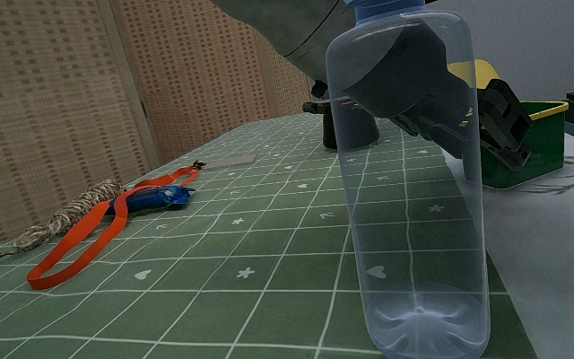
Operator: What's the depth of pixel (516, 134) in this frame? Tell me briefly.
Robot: Around 26.4 cm.
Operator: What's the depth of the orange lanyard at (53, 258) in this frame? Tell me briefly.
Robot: Around 36.4 cm.
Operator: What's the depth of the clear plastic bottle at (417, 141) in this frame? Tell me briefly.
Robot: Around 12.3 cm.
